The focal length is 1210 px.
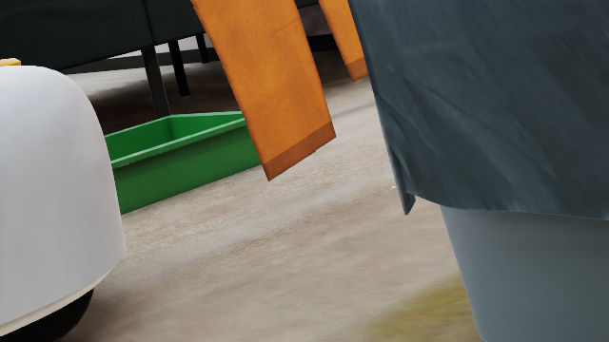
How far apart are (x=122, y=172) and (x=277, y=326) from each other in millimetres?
716

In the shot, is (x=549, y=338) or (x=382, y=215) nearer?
(x=549, y=338)

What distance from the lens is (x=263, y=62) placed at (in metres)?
1.46

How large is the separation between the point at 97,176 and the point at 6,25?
1.01m

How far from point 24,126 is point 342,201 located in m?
0.55

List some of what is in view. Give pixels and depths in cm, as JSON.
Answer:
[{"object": "trousers", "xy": [274, 61], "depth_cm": 146.8}]

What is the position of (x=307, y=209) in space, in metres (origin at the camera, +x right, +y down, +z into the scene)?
(0.004, 0.048, 1.500)

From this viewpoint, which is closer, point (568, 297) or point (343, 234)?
point (568, 297)

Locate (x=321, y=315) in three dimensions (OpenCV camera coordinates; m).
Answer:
(0.015, 0.128, 1.064)

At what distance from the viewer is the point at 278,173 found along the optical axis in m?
1.49

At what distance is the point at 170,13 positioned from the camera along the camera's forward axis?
87.84 inches

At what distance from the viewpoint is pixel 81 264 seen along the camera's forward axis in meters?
1.08

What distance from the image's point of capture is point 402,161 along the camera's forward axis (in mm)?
882

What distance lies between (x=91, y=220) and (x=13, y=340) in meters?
0.13

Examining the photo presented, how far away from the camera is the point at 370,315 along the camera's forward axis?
1034 mm

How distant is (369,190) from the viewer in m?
1.53

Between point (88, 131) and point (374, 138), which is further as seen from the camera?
point (374, 138)

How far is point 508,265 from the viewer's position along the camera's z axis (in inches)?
34.06
